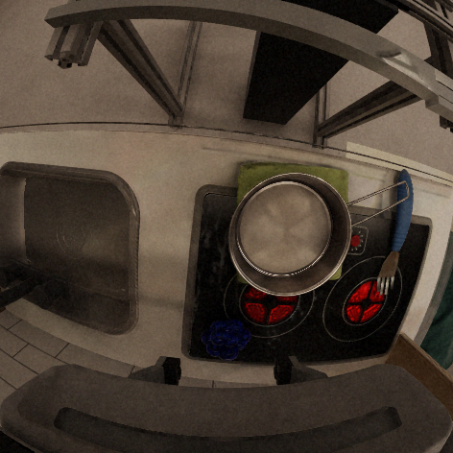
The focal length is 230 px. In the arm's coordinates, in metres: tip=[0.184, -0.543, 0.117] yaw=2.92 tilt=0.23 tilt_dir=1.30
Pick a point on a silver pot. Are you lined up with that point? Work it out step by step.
Silver pot: pixel (293, 253)
Going straight down, the gripper lands at: (227, 327)
Gap right in the picture ≈ 0.059 m
Gap up in the picture ≈ 0.067 m
Picture right, in the arm's axes = (cos(yaw), sin(yaw)) = (cos(2.92), sin(2.92)) = (-0.976, 0.220)
Picture up, in the arm's axes = (-sin(yaw), cos(yaw)) = (-0.220, -0.976)
Move = gap right × picture right + gap up × picture up = 0.059 × (-0.976, 0.220) + 0.067 × (-0.220, -0.976) = (-0.072, -0.052) m
Target = tip + move = (0.184, -0.543) + (-0.072, -0.052) = (0.112, -0.595) m
Length of the move = √((-0.072)² + (-0.052)²) = 0.089 m
Lined up (within 0.02 m)? 0.089 ≥ 0.02, so no
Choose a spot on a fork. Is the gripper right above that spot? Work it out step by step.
Fork: pixel (405, 219)
Going straight down, the gripper lands at: (227, 327)
Gap right in the picture ≈ 0.182 m
Gap up in the picture ≈ 0.097 m
Picture right, in the arm's axes = (cos(yaw), sin(yaw)) = (cos(2.92), sin(2.92)) = (-0.976, 0.220)
Picture up, in the arm's axes = (-sin(yaw), cos(yaw)) = (-0.220, -0.976)
Move = gap right × picture right + gap up × picture up = 0.182 × (-0.976, 0.220) + 0.097 × (-0.220, -0.976) = (-0.199, -0.055) m
Target = tip + move = (0.184, -0.543) + (-0.199, -0.055) = (-0.015, -0.598) m
Length of the move = √((-0.199)² + (-0.055)²) = 0.206 m
Lined up (within 0.02 m)? 0.206 ≥ 0.02, so no
